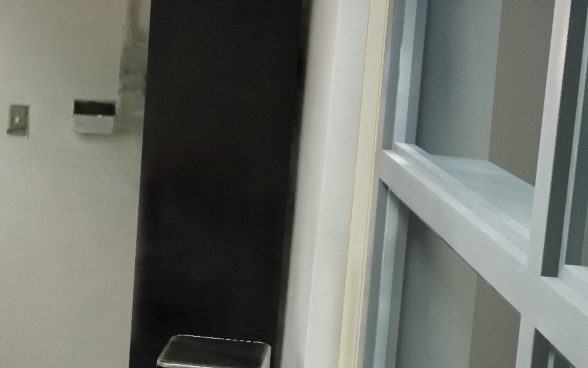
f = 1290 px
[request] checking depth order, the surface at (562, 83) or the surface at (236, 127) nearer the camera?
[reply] the surface at (562, 83)
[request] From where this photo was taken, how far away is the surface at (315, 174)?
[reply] 2.45 meters
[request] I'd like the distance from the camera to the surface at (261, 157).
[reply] 2.75 meters
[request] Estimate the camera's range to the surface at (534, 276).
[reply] 1.25 meters
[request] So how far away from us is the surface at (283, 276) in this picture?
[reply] 2.97 meters
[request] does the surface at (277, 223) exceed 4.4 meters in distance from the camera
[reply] no
